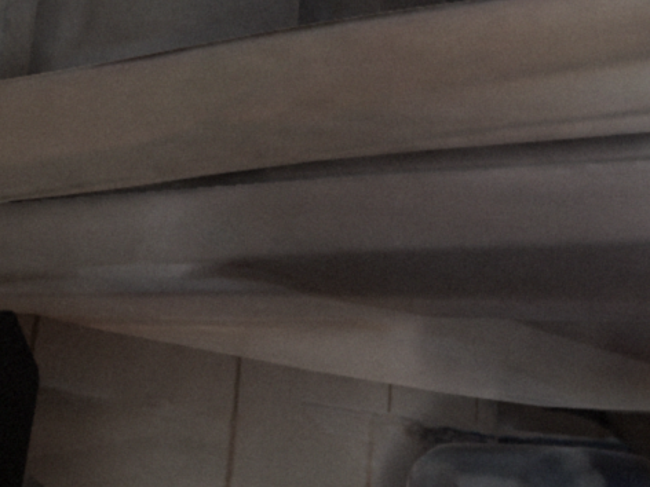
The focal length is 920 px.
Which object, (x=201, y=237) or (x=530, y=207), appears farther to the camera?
(x=201, y=237)

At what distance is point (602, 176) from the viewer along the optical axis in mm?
218

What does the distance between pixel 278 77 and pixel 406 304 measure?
0.080 m

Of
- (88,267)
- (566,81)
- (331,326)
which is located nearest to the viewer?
(566,81)

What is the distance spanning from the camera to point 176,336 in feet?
1.747

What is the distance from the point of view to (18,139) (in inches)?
12.40

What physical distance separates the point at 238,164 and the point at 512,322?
0.141 metres

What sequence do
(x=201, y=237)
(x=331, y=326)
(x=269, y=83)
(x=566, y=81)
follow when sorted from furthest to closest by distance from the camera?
(x=331, y=326)
(x=201, y=237)
(x=269, y=83)
(x=566, y=81)

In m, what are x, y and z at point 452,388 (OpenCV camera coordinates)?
(0.107, 0.123, 0.769)

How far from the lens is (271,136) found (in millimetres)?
260

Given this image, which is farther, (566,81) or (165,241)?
(165,241)

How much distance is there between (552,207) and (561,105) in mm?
25

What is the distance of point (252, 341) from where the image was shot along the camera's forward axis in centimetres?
52.2

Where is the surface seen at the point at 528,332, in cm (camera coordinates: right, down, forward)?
(8.4, 3.7, 37.6)

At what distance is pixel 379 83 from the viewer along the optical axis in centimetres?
24.5

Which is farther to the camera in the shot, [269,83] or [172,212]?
[172,212]

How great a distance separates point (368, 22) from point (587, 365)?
0.302m

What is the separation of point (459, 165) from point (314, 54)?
0.052 m

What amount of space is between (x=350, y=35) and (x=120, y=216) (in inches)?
3.98

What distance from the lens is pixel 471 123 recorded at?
0.230 m

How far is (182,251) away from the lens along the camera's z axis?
0.980ft

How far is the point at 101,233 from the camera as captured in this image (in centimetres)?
31.1

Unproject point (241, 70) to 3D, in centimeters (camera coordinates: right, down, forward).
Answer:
(-2.4, -5.0, 27.0)
